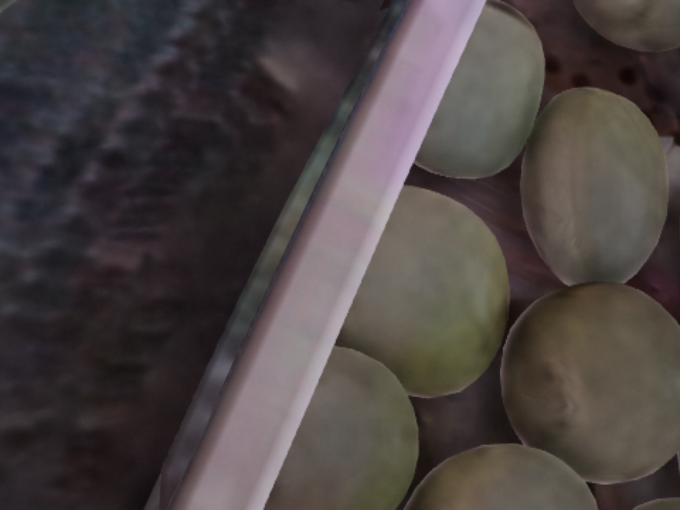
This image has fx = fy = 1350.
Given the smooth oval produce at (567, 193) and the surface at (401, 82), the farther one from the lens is the smooth oval produce at (567, 193).
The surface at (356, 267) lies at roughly 32.3 centimeters from the camera.
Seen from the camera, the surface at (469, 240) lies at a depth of 57.0 centimeters.
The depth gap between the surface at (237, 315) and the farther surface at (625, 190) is 20.5 centimeters.
